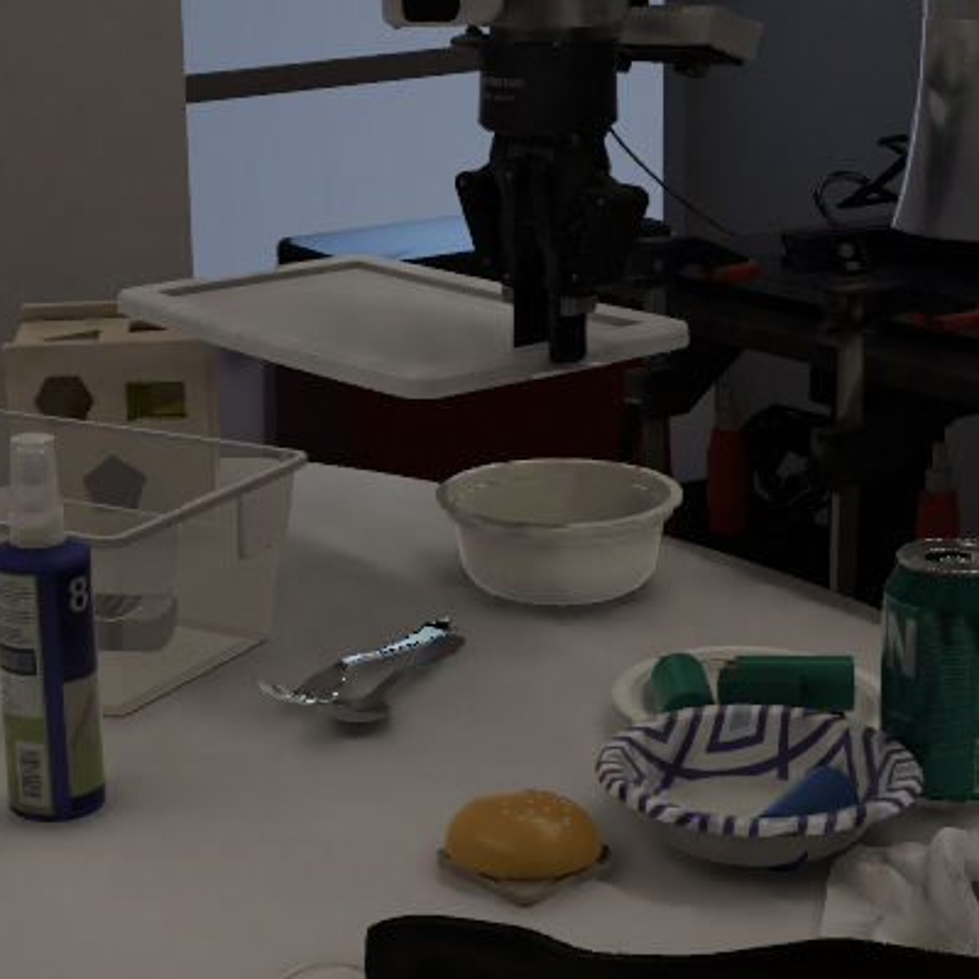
Length of the toy bun (longest side) in metres? Number only.

0.07

the blue spray bottle located at column 42, row 767 vs the white lid located at column 351, row 307, which is further away

white lid

